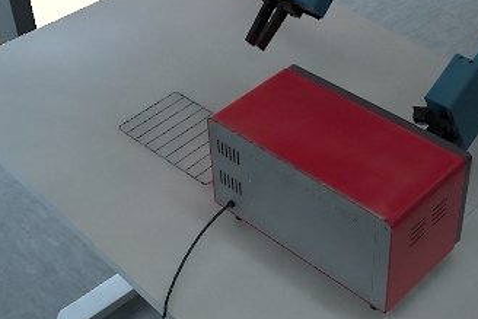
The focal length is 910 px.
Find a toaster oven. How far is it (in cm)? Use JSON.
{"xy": [322, 184], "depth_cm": 118.0}
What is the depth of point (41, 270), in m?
2.326
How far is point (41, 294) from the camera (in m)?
2.262
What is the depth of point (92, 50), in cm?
180.2
